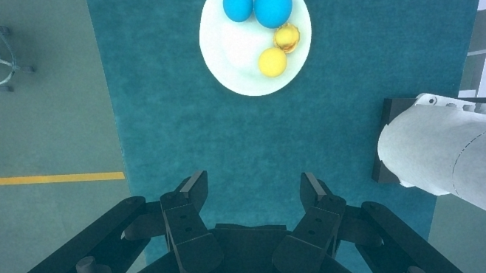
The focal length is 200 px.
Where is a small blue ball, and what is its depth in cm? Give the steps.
Position in the image: (239, 9)
Opposite edges: (223, 5), (253, 5)
Apparent size = 253 - 223 = 30 px
Actual size ~ 4.8 cm
Depth = focal length * actual size / apparent size = 200 * 4.8 / 30 = 32.0 cm
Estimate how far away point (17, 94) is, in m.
1.09
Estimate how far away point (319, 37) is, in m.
0.37
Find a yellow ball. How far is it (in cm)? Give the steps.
Position in the image: (270, 62)
Opposite edges: (257, 62), (287, 62)
Apparent size = 287 - 257 = 30 px
Actual size ~ 5.0 cm
Depth = focal length * actual size / apparent size = 200 * 5.0 / 30 = 33.3 cm
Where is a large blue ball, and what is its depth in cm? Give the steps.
Position in the image: (269, 13)
Opposite edges: (253, 9), (291, 9)
Apparent size = 291 - 253 = 38 px
Actual size ~ 6.0 cm
Depth = focal length * actual size / apparent size = 200 * 6.0 / 38 = 31.6 cm
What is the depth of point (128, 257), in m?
0.09
